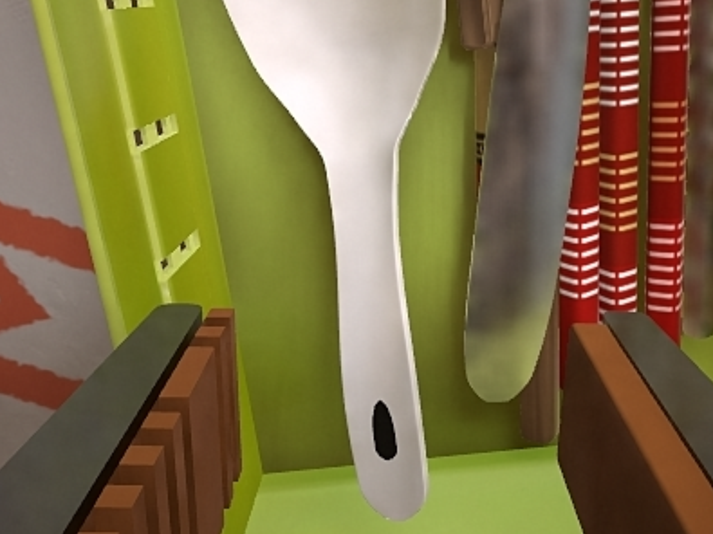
Depth to the steel chopstick at [703, 219], please. Tell me briefly. Answer: Roughly 0.139 metres.
Depth to the spot at pixel [154, 186], please. Tell me briefly. Answer: Roughly 0.121 metres.
Depth to the brown wooden chopstick at [547, 390], please. Tell me briefly. Answer: Roughly 0.149 metres.
Depth to the large steel spoon at [538, 197], please. Tell me briefly. Answer: Roughly 0.130 metres.
Depth to the spot at pixel [522, 395], please. Tell me briefly. Answer: Roughly 0.152 metres.
